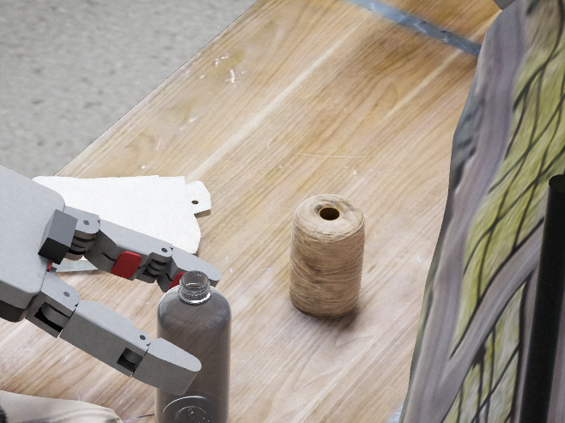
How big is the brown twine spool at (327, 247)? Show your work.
True size ≈ 12.0 cm
Endpoints: (321, 318), (332, 194)
Apparent size = √((332 - 321)² + (318 - 194)²) = 124 px
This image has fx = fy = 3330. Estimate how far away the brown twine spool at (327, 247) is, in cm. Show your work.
Depth = focal length · true size / apparent size = 3330 · 12.0 / 124 = 322.3 cm
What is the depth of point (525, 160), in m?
2.155
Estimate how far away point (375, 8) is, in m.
3.537
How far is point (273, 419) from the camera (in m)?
3.052
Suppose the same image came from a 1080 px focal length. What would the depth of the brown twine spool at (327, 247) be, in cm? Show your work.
Depth = focal length · true size / apparent size = 1080 · 12.0 / 124 = 104.5 cm
